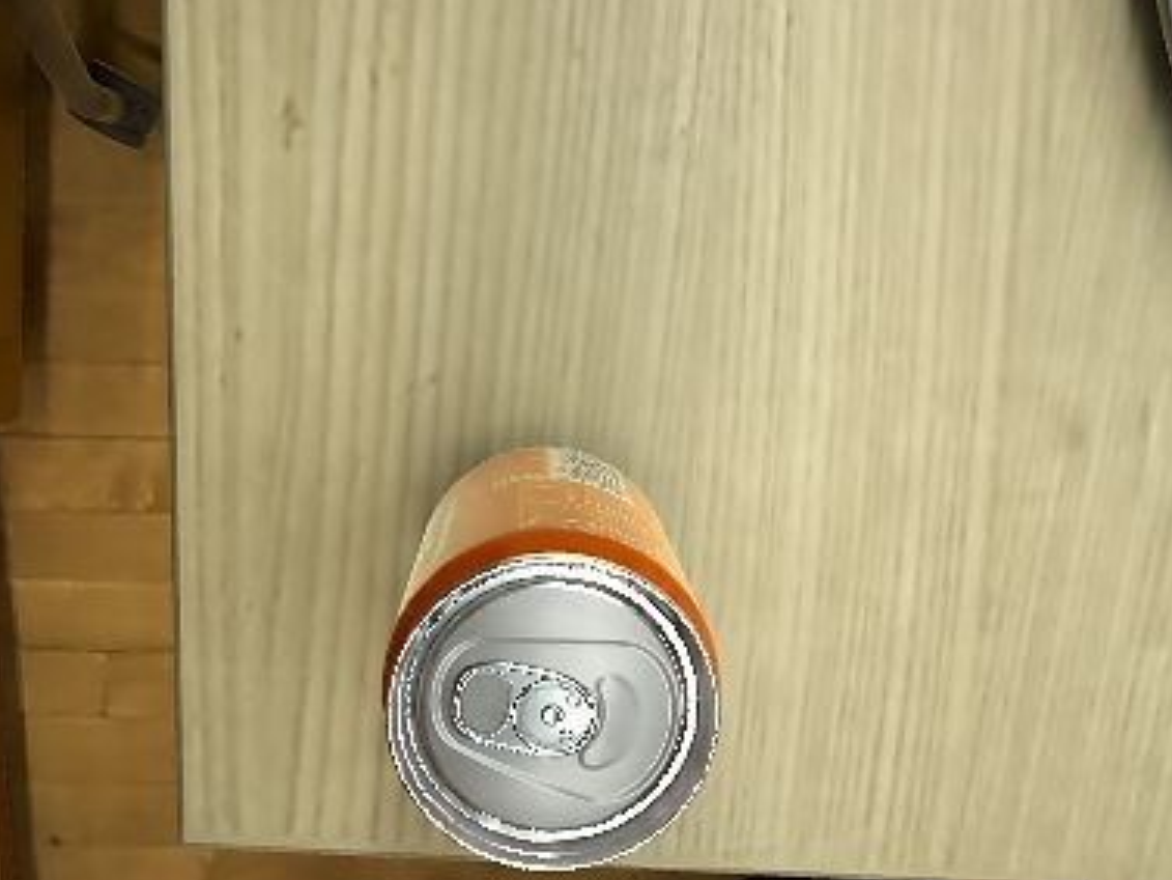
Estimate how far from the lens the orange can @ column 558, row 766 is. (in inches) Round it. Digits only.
8
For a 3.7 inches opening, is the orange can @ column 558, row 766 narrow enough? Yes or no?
Yes
